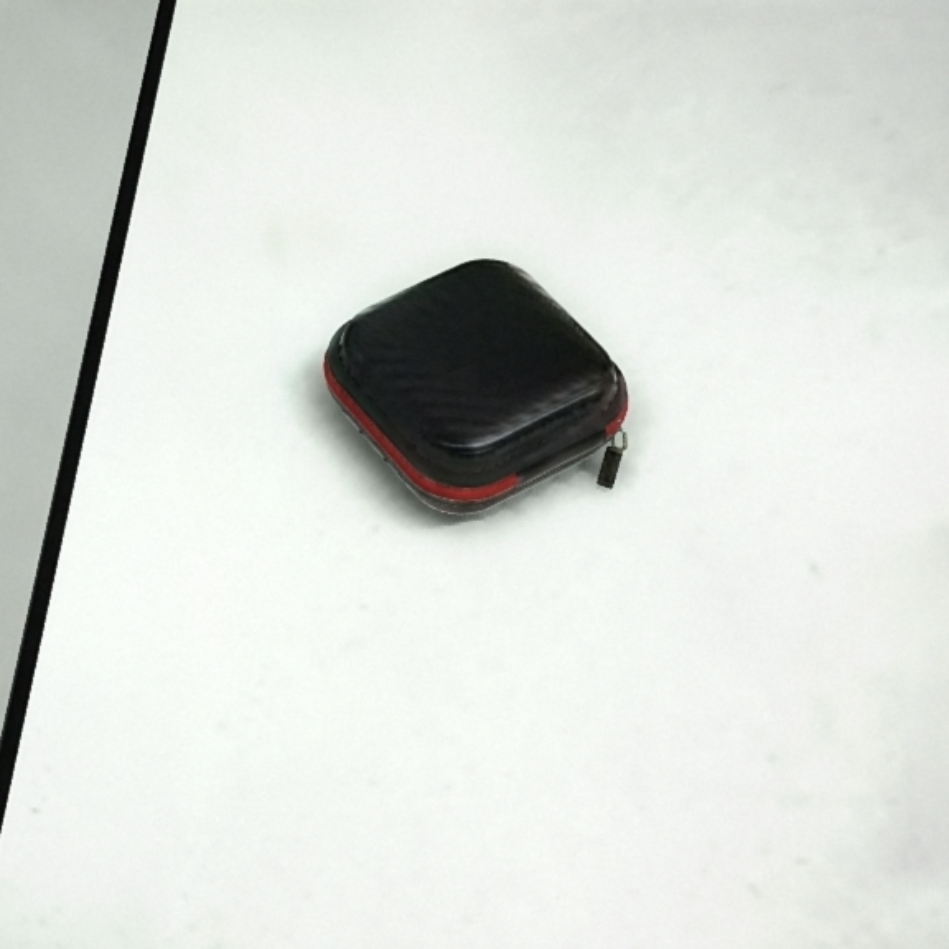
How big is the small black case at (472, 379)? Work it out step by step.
Actual size ≈ 7.2 cm
Opposite edges: (396, 293), (555, 474)
Size in pixels = √((555 - 396)² + (474 - 293)²) = 241 px
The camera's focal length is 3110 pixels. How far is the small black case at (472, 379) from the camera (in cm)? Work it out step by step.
Depth = focal length · actual size / size in pixels = 3110 · 7.2 / 241 = 92.9 cm
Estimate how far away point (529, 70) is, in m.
1.018
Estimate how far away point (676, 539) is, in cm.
88.7
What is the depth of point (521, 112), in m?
1.004
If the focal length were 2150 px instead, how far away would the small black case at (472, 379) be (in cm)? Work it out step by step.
Depth = focal length · actual size / size in pixels = 2150 · 7.2 / 241 = 64.2 cm
